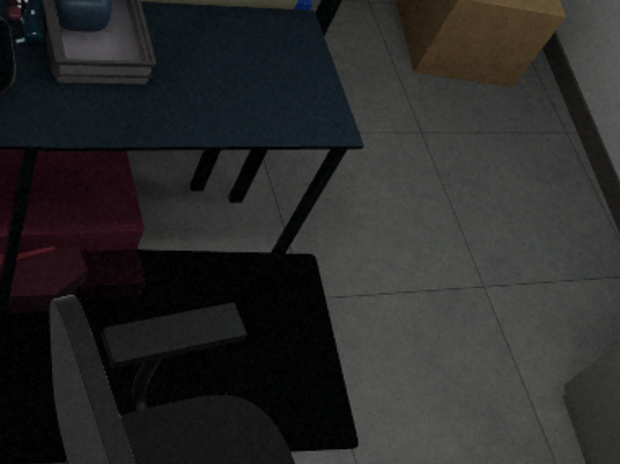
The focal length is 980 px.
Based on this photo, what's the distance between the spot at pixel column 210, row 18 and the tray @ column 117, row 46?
0.25 meters
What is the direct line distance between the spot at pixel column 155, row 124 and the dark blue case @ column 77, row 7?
0.28 meters
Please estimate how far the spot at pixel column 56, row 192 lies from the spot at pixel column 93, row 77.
0.60 meters
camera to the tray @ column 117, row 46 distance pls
2.04 meters
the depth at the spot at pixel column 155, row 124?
1.96 meters
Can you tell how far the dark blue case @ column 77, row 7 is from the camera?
1.95 meters
